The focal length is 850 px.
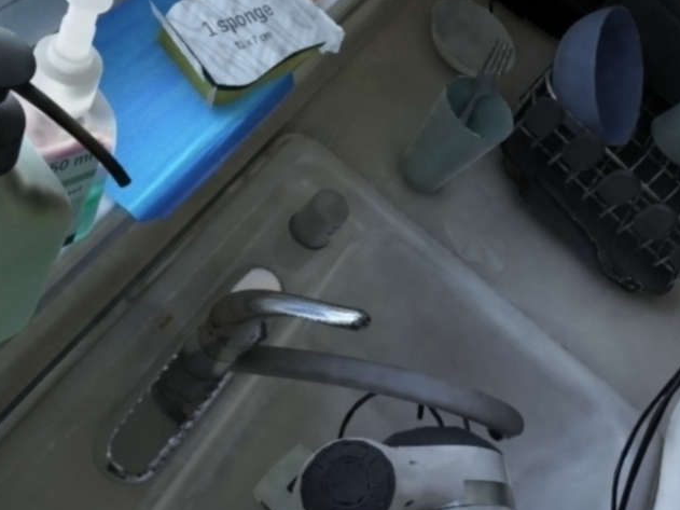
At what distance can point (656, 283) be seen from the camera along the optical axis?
3.576ft

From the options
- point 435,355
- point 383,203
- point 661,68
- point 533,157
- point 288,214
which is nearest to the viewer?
point 288,214

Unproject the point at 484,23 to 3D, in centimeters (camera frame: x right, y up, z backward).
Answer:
(20.5, 32.8, -120.2)

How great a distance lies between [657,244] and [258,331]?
685 millimetres

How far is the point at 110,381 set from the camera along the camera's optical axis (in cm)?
71.0

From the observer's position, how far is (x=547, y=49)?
1.289m

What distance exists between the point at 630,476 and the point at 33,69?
499 mm

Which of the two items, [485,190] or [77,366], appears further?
[485,190]

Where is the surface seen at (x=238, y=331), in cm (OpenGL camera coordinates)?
(-7.9, -6.0, -66.1)

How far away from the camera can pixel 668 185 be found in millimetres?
1215

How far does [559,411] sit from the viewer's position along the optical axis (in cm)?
97.6

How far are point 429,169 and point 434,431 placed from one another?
1.239 feet

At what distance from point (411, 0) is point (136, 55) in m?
0.711

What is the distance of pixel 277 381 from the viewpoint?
1001mm

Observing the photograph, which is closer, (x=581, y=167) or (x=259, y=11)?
(x=259, y=11)

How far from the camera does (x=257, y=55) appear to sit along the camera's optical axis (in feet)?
1.906

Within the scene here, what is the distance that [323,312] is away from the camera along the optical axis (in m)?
0.635
